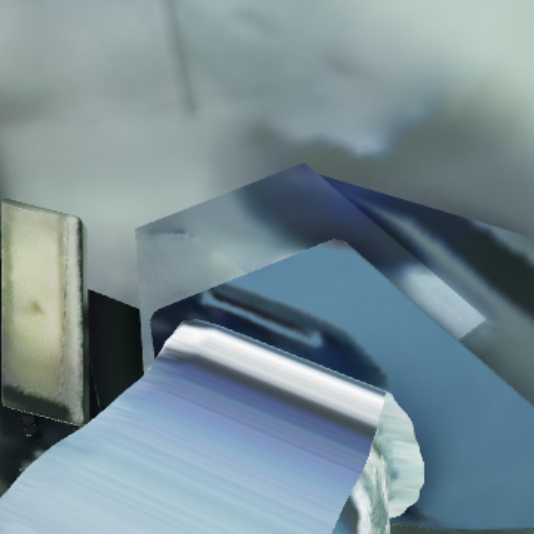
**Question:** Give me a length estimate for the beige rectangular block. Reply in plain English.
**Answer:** The actual length of the beige rectangular block is close to 2.8 inches.

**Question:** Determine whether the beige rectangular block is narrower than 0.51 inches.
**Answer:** no

